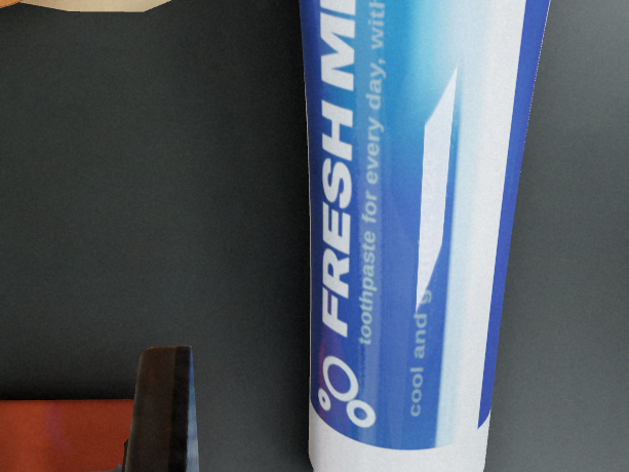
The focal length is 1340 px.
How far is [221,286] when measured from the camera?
0.888 feet

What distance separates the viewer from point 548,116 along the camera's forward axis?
26.6cm

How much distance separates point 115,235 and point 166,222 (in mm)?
11

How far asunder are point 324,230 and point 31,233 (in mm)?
71

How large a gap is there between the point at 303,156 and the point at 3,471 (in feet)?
0.277

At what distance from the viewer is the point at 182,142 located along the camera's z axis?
0.861 ft

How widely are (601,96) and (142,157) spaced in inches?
3.61

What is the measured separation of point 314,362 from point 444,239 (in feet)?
0.131

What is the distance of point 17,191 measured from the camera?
26.3cm

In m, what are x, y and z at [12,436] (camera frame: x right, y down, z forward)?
(-0.060, 0.040, 0.263)

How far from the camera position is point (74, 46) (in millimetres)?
256

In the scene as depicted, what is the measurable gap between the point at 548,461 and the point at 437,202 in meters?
0.095

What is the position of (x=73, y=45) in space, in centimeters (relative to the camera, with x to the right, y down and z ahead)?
(-4.7, -3.7, 25.6)

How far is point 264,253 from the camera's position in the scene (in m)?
0.269

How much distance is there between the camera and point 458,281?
0.726ft

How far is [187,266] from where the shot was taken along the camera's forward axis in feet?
0.882

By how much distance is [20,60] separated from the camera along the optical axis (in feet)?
0.839

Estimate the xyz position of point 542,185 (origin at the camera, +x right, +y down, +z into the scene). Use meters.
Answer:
(0.046, -0.010, 0.270)
